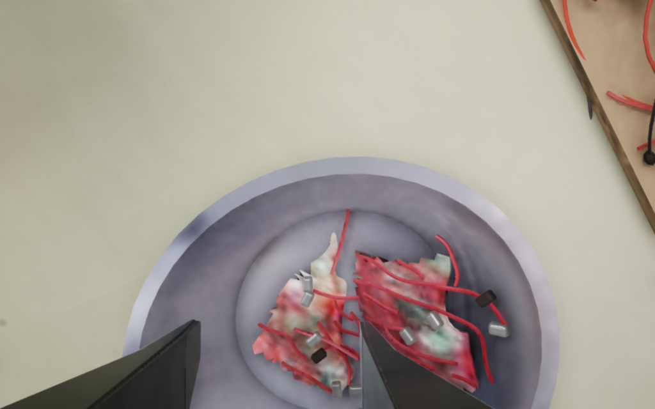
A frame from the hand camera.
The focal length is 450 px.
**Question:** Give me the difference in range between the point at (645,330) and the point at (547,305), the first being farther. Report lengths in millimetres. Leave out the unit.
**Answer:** 52

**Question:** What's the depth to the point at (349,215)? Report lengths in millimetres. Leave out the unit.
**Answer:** 180

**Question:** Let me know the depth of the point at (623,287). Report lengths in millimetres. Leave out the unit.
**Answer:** 179

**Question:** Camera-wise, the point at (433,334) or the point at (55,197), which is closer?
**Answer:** point at (433,334)

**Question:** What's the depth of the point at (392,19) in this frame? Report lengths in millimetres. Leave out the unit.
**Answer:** 175

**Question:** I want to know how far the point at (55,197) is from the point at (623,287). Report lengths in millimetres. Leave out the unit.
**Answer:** 234

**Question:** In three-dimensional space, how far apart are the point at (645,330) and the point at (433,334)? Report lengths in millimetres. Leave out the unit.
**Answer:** 90

